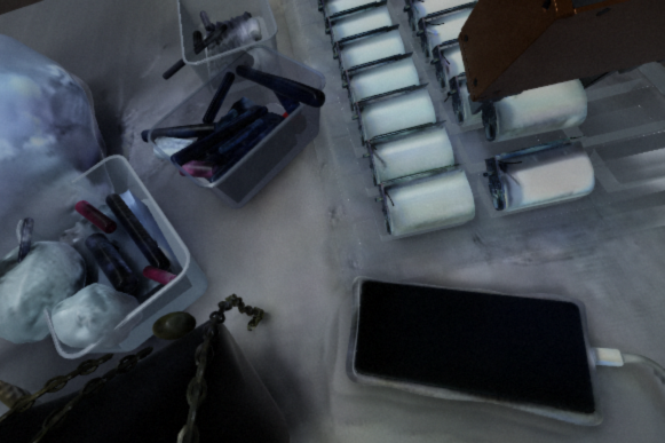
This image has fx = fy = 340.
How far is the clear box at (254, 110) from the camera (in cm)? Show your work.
Real size ≈ 15.9 cm
Edges: (185, 176), (303, 64)
Size in the image = √((303 − 185)² + (176 − 64)²) = 163 px
Distance = focal length × real size / size in the image = 340 × 15.9 / 163 = 33.2 cm
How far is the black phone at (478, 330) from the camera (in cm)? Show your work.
Real size ≈ 7.7 cm
Edges: (472, 400), (483, 289)
Size in the image = √((483 − 472)² + (400 − 289)²) = 112 px
Distance = focal length × real size / size in the image = 340 × 7.7 / 112 = 23.4 cm
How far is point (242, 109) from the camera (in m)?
0.371
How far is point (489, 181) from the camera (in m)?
0.293
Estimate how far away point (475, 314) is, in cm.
24.6
